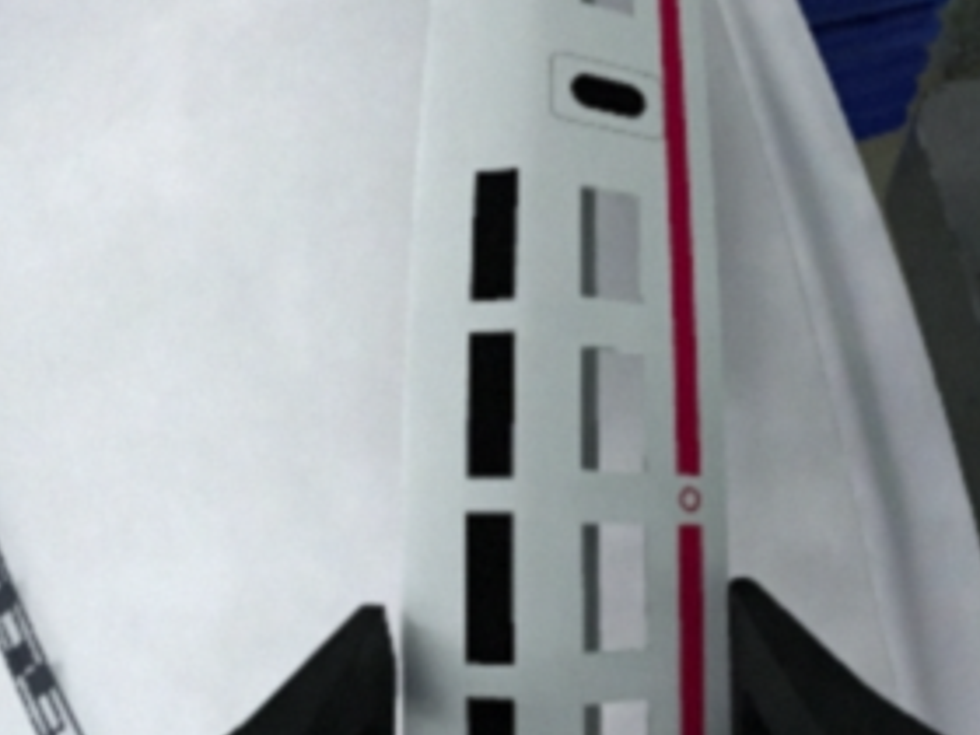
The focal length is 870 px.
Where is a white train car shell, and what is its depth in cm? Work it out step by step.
Pixel: (502, 113)
Edges: (409, 284), (716, 279)
Size in the image = √((716 − 409)² + (284 − 279)²) = 307 px
True size ≈ 4.2 cm
Depth = focal length × true size ÷ size in the image = 870 × 4.2 ÷ 307 = 11.9 cm
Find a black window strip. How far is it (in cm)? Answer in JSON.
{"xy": [36, 677], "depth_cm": 16.1}
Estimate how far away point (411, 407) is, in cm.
11.1
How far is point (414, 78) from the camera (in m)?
0.175
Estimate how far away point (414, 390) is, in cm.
11.1
